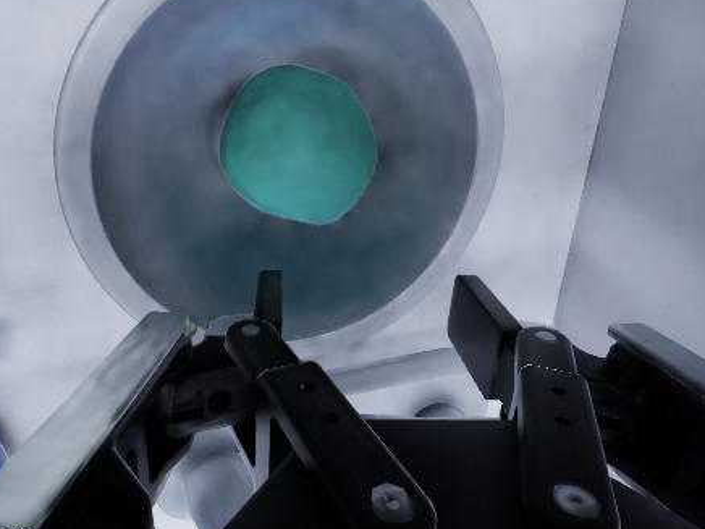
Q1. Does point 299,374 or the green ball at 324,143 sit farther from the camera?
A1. The green ball at 324,143

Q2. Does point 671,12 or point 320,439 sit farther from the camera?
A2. Point 671,12

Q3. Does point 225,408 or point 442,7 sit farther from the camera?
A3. Point 442,7

